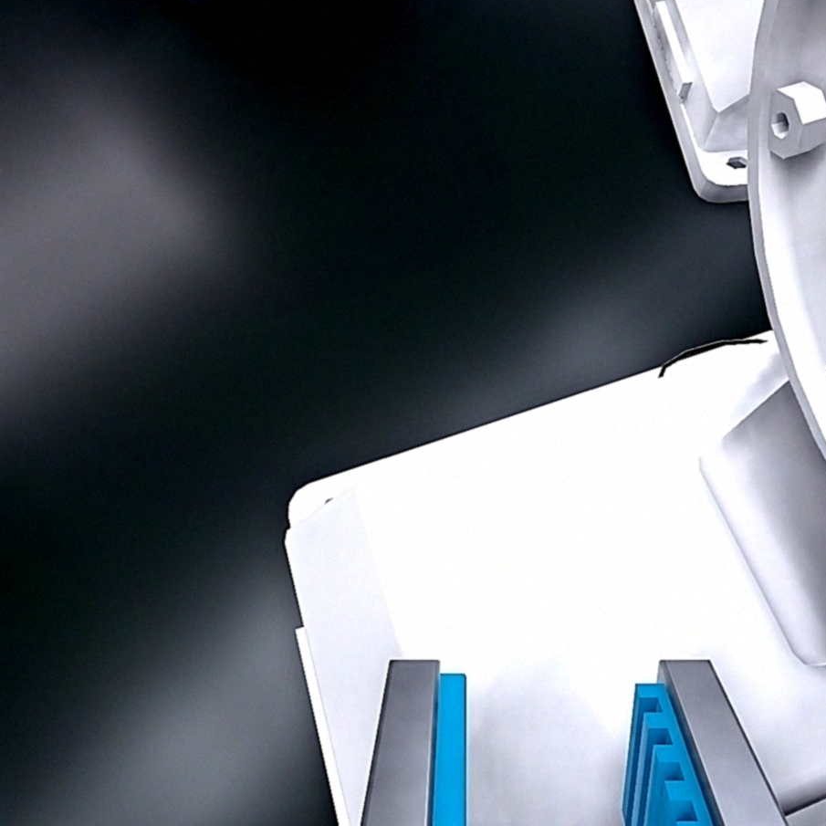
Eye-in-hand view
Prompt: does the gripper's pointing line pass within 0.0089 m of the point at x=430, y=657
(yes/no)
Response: No

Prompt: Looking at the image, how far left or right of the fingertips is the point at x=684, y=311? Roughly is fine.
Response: Looks like 0.05 m right.

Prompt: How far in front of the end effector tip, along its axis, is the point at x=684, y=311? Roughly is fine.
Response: 0.12 m from the fingertips.

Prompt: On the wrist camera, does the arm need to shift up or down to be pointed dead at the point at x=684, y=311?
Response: Up in the wrist-cam view.

